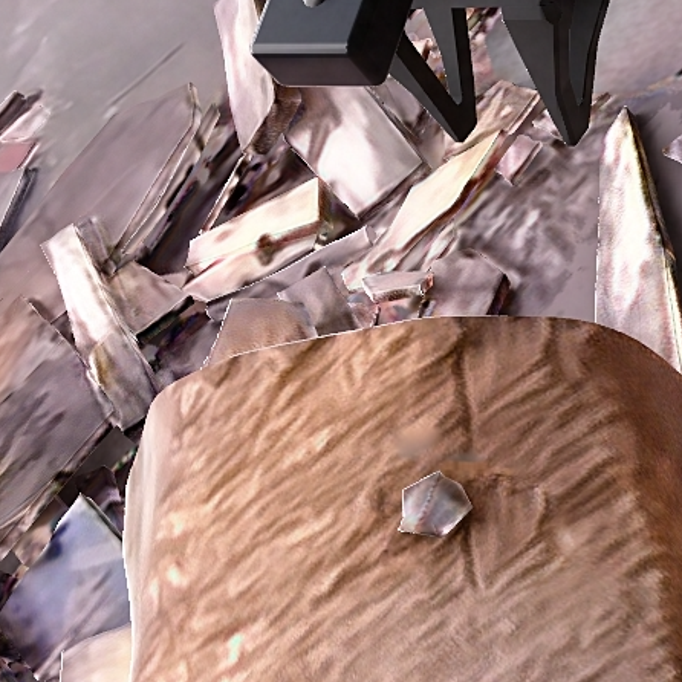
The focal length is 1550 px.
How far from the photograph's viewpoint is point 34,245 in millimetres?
828

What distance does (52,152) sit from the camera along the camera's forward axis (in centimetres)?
94.4

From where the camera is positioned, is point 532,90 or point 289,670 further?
point 532,90

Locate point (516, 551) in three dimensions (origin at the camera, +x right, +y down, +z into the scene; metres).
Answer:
(0.044, 0.053, 0.395)

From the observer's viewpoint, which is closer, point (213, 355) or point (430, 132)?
point (213, 355)

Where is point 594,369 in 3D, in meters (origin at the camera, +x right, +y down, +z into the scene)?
(0.068, 0.008, 0.417)

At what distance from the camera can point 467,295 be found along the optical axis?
0.643 metres

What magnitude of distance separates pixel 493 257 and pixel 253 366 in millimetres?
245

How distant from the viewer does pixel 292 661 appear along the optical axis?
40.3 cm

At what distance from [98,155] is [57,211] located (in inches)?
1.56

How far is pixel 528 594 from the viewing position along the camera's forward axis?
389 millimetres

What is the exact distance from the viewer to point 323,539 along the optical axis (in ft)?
1.344

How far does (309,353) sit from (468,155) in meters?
0.287

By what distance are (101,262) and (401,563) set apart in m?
0.430

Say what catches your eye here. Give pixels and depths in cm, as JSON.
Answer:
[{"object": "pale kindling", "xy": [107, 360], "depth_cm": 73.1}, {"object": "small grey flake", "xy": [425, 502], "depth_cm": 40.2}, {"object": "long pale wood splinter", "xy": [656, 315], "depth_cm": 57.3}]

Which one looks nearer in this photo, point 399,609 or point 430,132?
point 399,609

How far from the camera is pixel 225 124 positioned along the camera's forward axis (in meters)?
0.844

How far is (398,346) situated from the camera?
0.425 m
